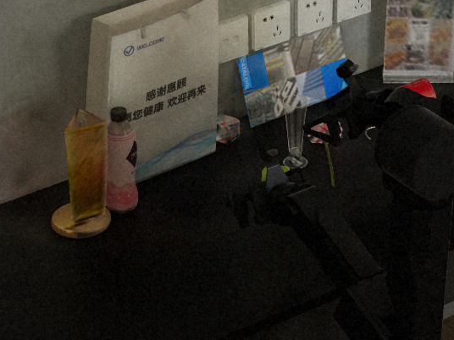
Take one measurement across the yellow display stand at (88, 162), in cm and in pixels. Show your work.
Physical size ≈ 23.1 cm
Opposite edges: (78, 238), (96, 115)
Size in pixels = √((96 - 78)² + (238 - 115)²) = 124 px
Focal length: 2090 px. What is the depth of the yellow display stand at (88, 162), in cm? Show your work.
Depth = focal length · physical size / size in pixels = 2090 · 23.1 / 124 = 389.3 cm
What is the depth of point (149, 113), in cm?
389.5
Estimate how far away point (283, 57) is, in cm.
417.0
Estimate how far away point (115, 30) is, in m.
3.85
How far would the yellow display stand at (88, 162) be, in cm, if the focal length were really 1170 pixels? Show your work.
Depth = focal length · physical size / size in pixels = 1170 · 23.1 / 124 = 218.0 cm
